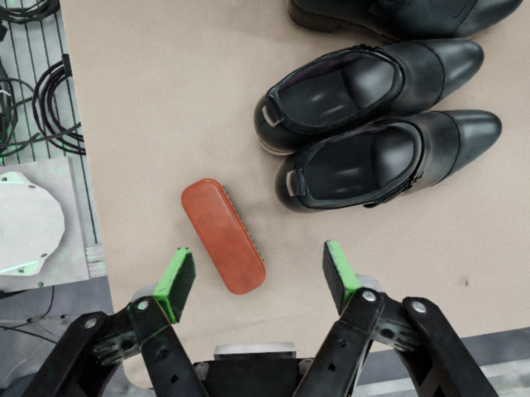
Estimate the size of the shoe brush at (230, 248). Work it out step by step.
True span ≈ 13.7 cm
Edges: (195, 182), (253, 290)
Apparent span = √((253 - 195)² + (290 - 182)²) = 123 px
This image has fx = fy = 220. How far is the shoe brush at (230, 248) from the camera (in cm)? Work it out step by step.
Depth = focal length · true span / apparent span = 220 · 13.7 / 123 = 24.5 cm
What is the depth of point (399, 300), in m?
0.29
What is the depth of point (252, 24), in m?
0.28
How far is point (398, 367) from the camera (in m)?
1.20
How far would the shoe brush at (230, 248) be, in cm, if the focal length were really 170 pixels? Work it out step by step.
Depth = focal length · true span / apparent span = 170 · 13.7 / 123 = 18.9 cm
